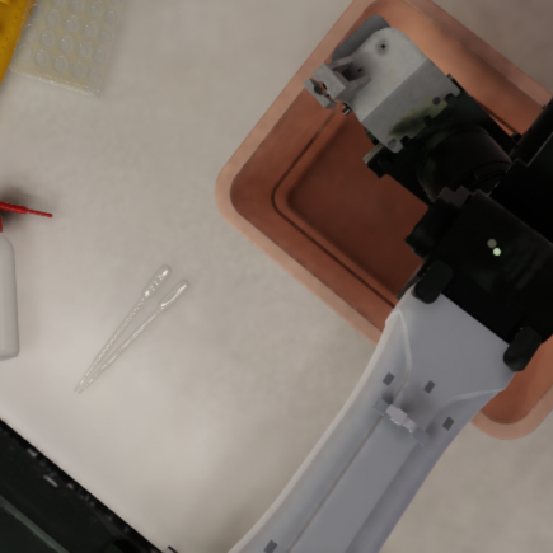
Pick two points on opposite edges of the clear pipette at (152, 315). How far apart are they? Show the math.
Physical span ≈ 13.7 cm
Opposite edges: (87, 381), (188, 280)
Span in pixels = √((188 - 87)² + (381 - 280)²) = 143 px
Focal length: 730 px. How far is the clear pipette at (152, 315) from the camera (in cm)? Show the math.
Depth = focal length · physical span / span in pixels = 730 · 13.7 / 143 = 69.9 cm
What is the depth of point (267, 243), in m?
0.53
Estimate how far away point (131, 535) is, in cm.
68.9
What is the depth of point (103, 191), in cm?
68.6
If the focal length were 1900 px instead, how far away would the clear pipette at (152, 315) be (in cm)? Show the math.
Depth = focal length · physical span / span in pixels = 1900 · 13.7 / 143 = 182.0 cm
